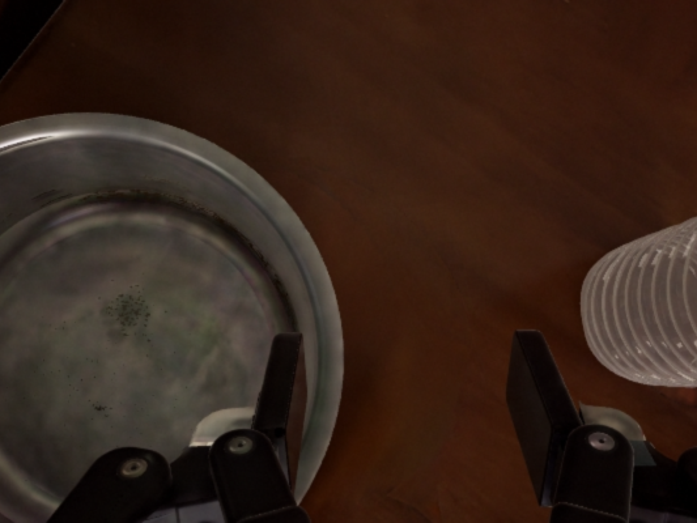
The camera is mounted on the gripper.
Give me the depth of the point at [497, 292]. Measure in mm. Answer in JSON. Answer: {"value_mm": 323}
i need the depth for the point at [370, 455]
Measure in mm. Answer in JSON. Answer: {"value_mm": 306}
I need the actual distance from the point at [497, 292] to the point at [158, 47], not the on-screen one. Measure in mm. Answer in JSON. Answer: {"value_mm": 183}
